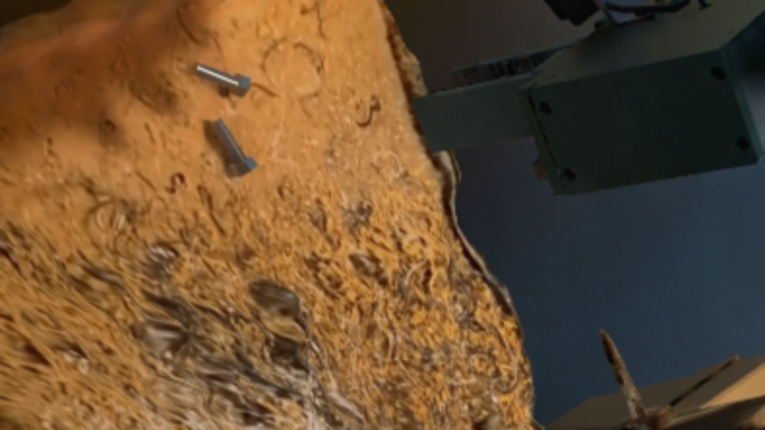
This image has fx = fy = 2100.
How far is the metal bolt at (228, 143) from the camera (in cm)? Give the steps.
Actual size ≈ 2.7 cm
Endpoints: (214, 122), (248, 172)
Size in pixels = sqrt((248 - 214)^2 + (172 - 122)^2) = 60 px
Distance = focal length * actual size / size in pixels = 2100 * 2.7 / 60 = 94.5 cm
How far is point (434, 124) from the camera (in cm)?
86.8
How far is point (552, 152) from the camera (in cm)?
77.5
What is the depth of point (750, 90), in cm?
73.6
